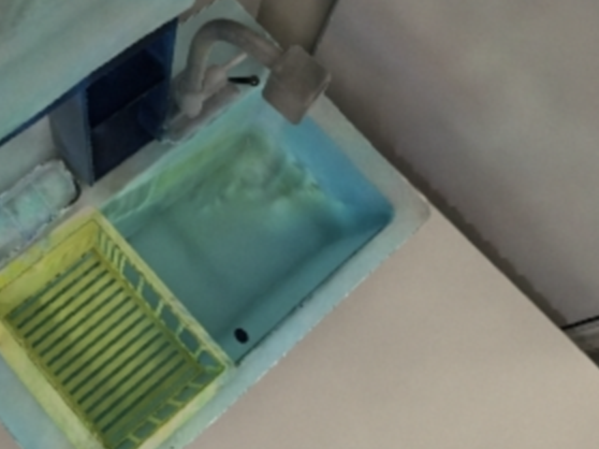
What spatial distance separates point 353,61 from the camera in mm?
841

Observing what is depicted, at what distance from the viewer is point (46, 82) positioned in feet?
1.299

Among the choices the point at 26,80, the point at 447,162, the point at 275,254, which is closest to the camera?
the point at 26,80

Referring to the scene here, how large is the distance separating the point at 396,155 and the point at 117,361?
456 millimetres

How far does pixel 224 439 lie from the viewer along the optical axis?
0.651m

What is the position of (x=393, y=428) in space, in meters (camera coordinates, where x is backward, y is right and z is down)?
(-0.696, 0.091, 0.197)

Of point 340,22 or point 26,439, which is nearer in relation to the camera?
point 26,439

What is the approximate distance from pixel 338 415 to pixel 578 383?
263 millimetres

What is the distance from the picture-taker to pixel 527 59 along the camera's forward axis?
2.135ft

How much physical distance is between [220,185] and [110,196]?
0.509 feet

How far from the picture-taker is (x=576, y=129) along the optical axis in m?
0.663

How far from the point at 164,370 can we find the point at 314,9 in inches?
17.94

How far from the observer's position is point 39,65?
39.1 cm

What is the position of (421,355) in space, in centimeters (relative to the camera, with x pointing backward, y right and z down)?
(-72.9, 12.2, 13.2)

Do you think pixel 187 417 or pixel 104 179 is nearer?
pixel 187 417

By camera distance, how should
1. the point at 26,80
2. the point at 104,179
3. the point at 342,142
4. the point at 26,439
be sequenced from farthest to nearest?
the point at 342,142
the point at 104,179
the point at 26,439
the point at 26,80

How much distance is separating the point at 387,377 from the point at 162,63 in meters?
0.377

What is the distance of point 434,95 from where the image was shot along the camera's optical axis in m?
0.775

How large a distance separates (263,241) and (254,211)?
1.29 inches

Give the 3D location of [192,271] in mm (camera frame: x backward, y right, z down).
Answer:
(-687, -104, 46)

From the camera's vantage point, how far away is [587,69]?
2.008ft

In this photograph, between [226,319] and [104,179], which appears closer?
[104,179]

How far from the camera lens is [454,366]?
0.733 metres
